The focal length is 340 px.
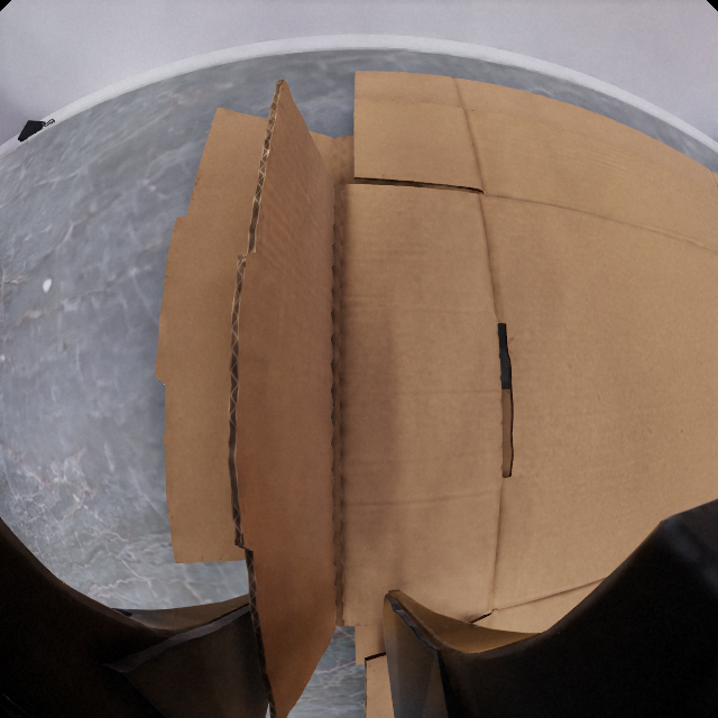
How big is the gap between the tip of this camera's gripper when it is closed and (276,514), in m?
0.051

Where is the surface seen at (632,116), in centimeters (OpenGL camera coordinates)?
(21.0, 18.7, -15.7)

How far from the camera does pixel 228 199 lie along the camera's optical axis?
0.112m

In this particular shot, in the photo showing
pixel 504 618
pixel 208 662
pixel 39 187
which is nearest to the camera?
pixel 208 662

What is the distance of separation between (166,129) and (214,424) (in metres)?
0.169

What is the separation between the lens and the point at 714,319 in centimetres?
13.0

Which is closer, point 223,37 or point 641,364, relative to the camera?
point 641,364

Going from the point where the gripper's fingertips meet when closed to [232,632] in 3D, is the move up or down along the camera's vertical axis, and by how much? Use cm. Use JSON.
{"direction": "up", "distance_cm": 2.1}

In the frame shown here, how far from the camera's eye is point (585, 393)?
0.122 metres

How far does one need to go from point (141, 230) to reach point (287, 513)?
0.469ft

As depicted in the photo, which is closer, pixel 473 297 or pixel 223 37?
pixel 473 297

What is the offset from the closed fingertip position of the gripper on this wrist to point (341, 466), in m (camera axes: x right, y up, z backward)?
(0.001, 0.038, -0.017)

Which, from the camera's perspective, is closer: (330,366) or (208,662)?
(208,662)

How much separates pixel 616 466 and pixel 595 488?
1.5 centimetres

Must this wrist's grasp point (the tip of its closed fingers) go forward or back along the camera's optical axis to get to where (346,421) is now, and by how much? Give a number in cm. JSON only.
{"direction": "forward", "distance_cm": 2.0}

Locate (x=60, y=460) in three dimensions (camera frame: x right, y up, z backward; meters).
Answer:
(-0.145, -0.049, -0.117)

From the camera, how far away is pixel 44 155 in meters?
0.144

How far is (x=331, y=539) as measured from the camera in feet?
0.350

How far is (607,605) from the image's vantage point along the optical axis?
13 mm

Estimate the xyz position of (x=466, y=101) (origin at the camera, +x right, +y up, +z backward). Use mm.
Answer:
(59, 141, -145)

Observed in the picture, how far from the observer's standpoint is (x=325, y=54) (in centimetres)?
15.3

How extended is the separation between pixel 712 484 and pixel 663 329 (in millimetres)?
104

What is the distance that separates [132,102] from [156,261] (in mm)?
141

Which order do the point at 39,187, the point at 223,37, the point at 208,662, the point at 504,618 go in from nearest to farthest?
the point at 208,662
the point at 504,618
the point at 39,187
the point at 223,37

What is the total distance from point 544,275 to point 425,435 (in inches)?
3.31

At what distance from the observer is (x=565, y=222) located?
0.133 m

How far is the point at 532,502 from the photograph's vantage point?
4.55 inches
